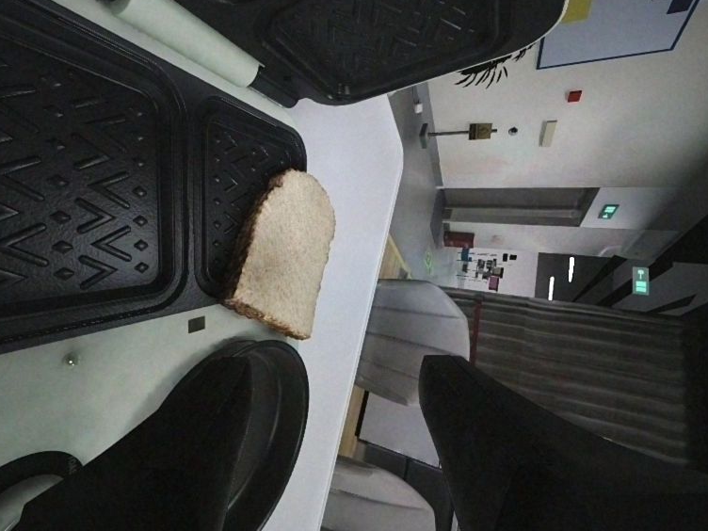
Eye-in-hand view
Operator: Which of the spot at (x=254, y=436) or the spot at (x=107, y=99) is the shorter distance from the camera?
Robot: The spot at (x=107, y=99), by the look of it.
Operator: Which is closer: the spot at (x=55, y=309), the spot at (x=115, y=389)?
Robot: It looks like the spot at (x=55, y=309) is nearer.
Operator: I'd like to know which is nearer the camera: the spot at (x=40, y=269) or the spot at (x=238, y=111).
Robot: The nearer one is the spot at (x=40, y=269).
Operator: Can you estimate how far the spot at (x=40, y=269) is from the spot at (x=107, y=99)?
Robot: Estimated: 8.3 cm.
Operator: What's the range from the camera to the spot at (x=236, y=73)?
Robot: 19.4 cm, roughly.
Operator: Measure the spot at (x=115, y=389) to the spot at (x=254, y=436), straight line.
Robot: Best guess: 15.5 cm.
